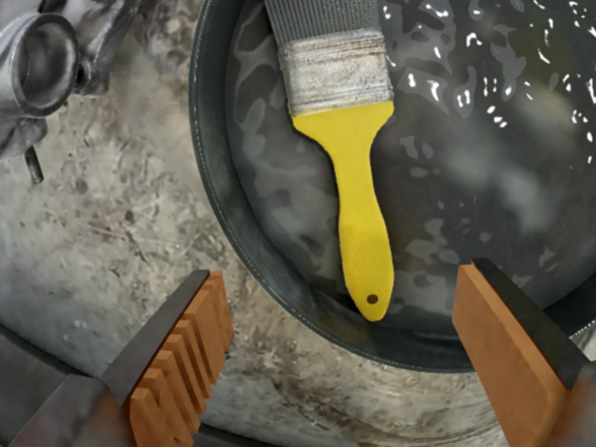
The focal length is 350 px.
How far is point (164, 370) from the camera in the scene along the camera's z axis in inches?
1.75

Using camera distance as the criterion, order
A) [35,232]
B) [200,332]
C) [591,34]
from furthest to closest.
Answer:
[35,232] → [591,34] → [200,332]

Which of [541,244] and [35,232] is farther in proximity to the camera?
[35,232]

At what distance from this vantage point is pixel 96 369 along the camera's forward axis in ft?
0.856

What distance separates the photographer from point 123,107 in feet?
0.612

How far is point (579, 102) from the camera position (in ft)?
0.454

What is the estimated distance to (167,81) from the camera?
180 mm

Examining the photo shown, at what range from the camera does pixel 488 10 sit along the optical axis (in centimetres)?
13.1

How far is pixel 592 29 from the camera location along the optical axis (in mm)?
123

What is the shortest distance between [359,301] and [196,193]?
0.111 meters

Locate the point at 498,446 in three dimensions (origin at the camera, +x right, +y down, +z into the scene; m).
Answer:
(0.192, 0.218, 0.254)

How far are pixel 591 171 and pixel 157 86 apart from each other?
253mm

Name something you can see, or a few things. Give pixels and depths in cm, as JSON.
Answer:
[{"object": "yellow paint brush", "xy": [328, 110], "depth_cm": 14.8}]

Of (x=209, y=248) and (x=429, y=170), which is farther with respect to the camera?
(x=209, y=248)

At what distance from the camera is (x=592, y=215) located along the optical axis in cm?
15.6

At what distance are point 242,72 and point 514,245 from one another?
16.9 cm

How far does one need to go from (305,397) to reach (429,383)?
0.094 meters

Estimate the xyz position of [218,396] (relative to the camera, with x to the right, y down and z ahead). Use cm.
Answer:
(-6.6, 13.7, 25.2)
